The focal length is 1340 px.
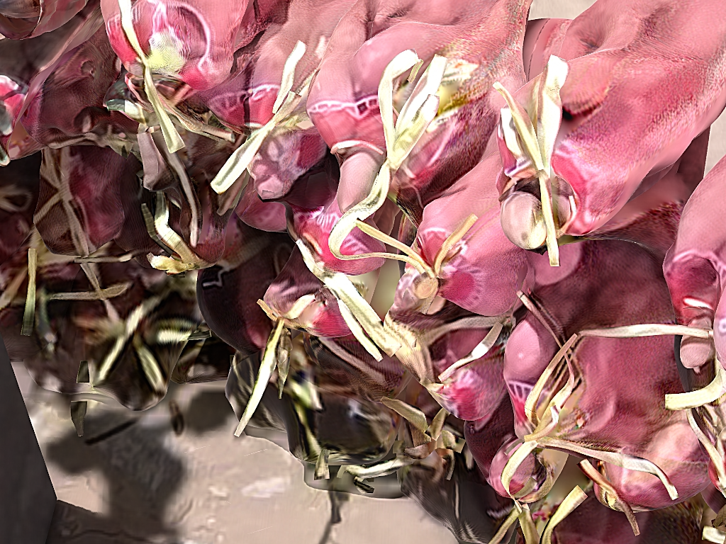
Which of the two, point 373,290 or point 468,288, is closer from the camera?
point 468,288

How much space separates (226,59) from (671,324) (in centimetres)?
42.0

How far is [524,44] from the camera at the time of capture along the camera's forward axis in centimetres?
118.4

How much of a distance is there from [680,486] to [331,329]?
0.347m

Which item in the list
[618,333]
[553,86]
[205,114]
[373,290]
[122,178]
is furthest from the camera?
[122,178]

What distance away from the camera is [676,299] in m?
1.082

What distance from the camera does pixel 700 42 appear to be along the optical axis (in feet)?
3.431

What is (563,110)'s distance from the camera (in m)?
0.985

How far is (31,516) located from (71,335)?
0.223m

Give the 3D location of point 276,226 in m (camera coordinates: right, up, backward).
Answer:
(-0.084, 0.044, -1.302)

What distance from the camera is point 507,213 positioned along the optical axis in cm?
99.8

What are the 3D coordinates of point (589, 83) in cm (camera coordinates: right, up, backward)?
(16.8, 13.9, -99.3)

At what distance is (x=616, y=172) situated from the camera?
0.979 meters

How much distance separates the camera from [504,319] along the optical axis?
3.831 feet

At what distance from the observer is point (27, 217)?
1365 mm

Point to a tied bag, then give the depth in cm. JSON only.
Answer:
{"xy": [170, 49], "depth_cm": 107.6}

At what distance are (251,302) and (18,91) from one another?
1.014 feet
